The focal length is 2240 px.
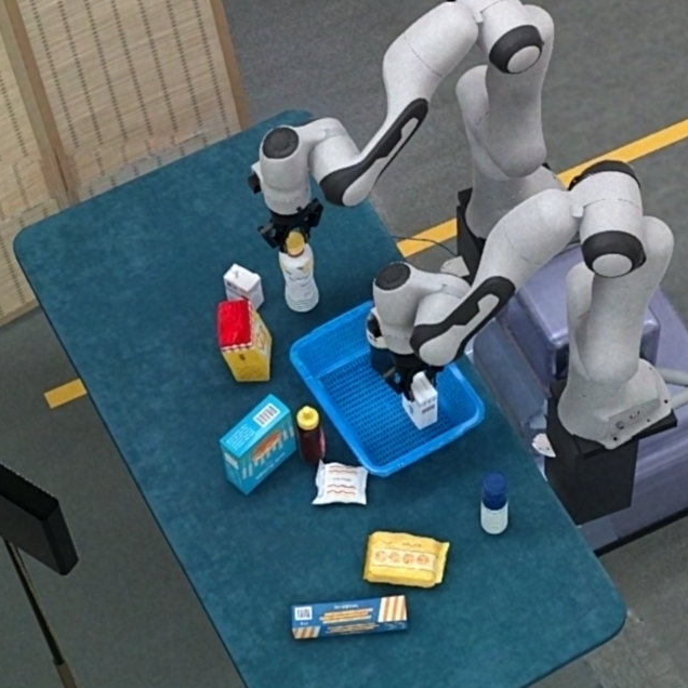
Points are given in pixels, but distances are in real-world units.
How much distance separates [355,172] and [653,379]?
768 mm

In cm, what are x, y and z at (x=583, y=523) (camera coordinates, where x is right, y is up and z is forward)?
(50.4, -37.7, 470.6)

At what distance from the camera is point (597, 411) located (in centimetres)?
433.3

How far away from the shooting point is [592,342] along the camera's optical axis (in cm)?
407.8

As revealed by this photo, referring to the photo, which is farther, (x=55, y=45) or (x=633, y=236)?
(x=55, y=45)

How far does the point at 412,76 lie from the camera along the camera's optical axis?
13.299 ft

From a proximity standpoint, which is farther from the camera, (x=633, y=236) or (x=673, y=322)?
(x=673, y=322)

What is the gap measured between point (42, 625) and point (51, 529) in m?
0.54

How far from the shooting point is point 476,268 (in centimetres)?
474.6

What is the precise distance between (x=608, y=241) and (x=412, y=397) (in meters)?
0.68

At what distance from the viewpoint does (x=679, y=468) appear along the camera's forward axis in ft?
15.74

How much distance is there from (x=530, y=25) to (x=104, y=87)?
124.0 cm

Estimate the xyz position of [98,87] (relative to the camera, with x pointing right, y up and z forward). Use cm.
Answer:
(-54.0, 56.6, 493.8)

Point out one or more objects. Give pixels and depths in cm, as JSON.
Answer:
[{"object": "light blue cereal box", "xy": [245, 470], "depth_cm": 433.1}, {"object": "blue basket", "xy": [308, 369], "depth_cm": 450.3}, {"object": "white juice bottle", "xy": [299, 269], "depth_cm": 441.6}, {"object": "long blue box", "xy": [303, 625], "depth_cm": 421.7}]

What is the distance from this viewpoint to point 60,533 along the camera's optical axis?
3.19 m

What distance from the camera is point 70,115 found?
16.298 feet

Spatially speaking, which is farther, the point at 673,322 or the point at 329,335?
the point at 673,322

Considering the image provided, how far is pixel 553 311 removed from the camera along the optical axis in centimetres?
455.5
